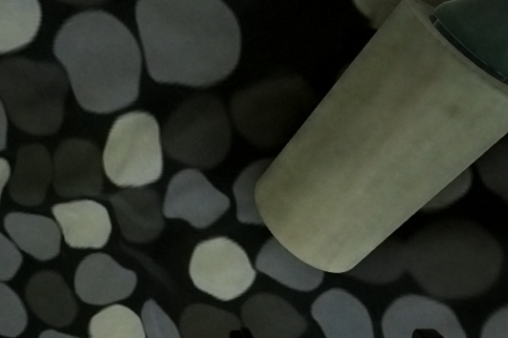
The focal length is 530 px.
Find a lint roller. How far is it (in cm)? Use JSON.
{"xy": [454, 66], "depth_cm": 17.0}
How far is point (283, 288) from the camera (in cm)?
30.3
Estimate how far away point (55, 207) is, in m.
0.327
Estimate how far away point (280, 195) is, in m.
0.226
